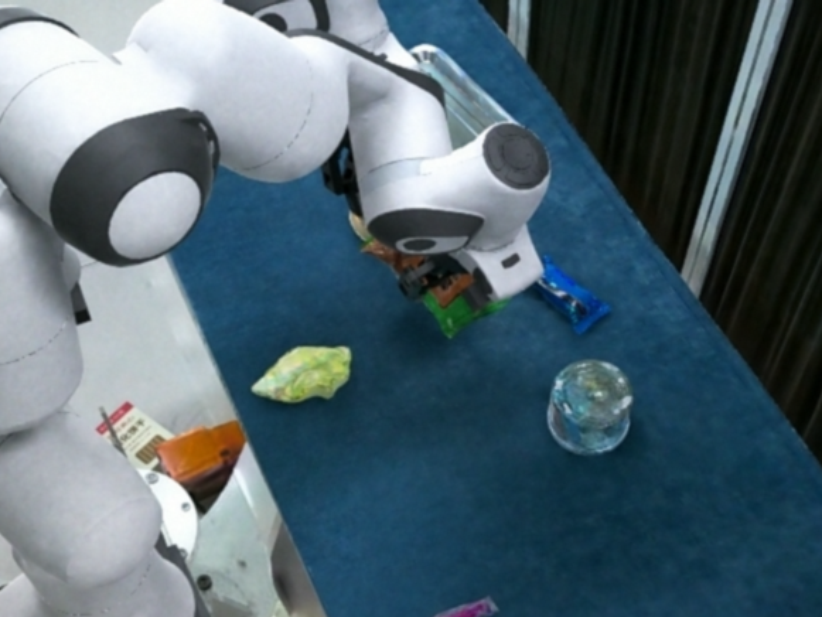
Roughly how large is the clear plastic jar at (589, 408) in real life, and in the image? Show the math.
Physical span: about 10.9 cm
Opposite edges: (581, 449), (599, 360)
Span in the image = sqrt((599 - 581)^2 + (449 - 360)^2) = 91 px
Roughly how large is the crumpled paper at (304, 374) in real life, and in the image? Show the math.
Physical span: about 10.1 cm
Opposite edges: (264, 374), (349, 374)
Span in the image = 349 - 264 = 85 px
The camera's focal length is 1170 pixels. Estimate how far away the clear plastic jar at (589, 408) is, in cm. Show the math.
Distance = focal length * physical span / span in the image = 1170 * 10.9 / 91 = 140.1 cm
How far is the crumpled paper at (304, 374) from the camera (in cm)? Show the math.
Distance = focal length * physical span / span in the image = 1170 * 10.1 / 85 = 139.0 cm
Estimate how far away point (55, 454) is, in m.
0.93
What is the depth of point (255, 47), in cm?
82.7
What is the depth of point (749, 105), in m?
1.51
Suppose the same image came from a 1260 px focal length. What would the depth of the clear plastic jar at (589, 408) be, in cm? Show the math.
Distance = focal length * physical span / span in the image = 1260 * 10.9 / 91 = 150.9 cm
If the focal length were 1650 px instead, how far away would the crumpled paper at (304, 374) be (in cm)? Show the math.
Distance = focal length * physical span / span in the image = 1650 * 10.1 / 85 = 196.1 cm
